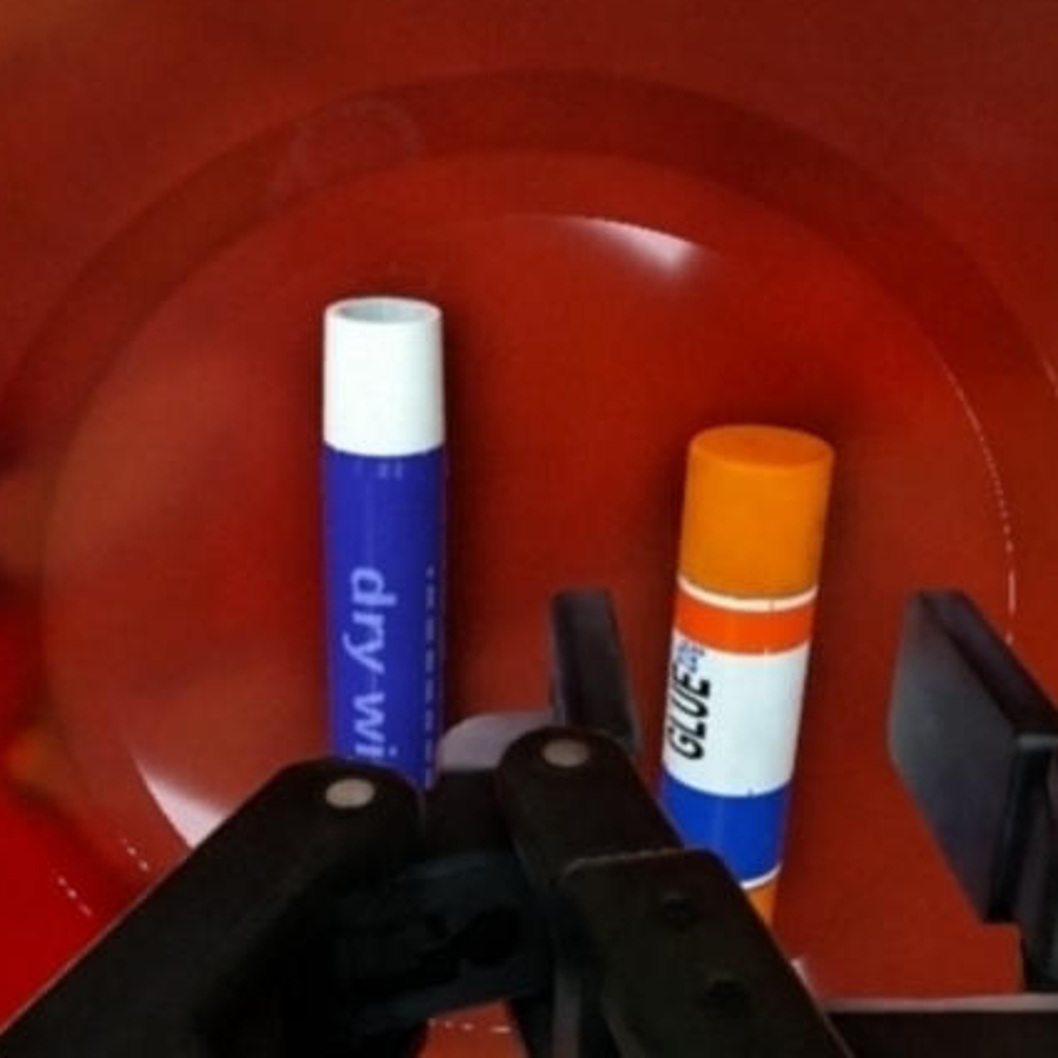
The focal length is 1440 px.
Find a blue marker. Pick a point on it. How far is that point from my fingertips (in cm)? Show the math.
Where the fingertips would meet: pixel (751, 657), depth ≈ 17.0 cm
Blue marker: pixel (407, 494), depth ≈ 19.3 cm
Forward = object depth - fingertip depth = 19.3 - 17.0 = 2.3 cm
Right of the fingertips ≈ -4.2 cm
Down from the fingertips ≈ -2.2 cm
Total distance = sqrt(forward^2 + right^2 + down^2) = sqrt(2.3^2 + (-4.2)^2 + (-2.2)^2) = 5.3 cm
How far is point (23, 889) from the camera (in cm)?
23.3
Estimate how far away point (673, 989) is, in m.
0.089
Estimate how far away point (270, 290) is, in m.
0.199
